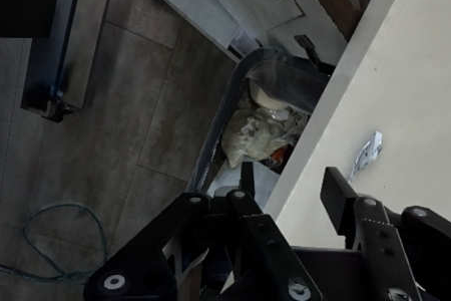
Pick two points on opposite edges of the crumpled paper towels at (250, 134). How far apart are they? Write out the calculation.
Physical size ≈ 15.7 cm
Opposite edges: (221, 144), (281, 124)
Apparent size = √((281 - 221)² + (144 - 124)²) = 63 px
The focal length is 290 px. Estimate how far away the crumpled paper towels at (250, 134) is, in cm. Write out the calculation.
Depth = focal length · physical size / apparent size = 290 · 15.7 / 63 = 72.3 cm
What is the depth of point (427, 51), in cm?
20.4
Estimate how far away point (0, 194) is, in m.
1.158
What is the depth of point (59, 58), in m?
0.838
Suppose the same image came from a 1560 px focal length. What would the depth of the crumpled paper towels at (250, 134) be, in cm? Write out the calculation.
Depth = focal length · physical size / apparent size = 1560 · 15.7 / 63 = 388.8 cm
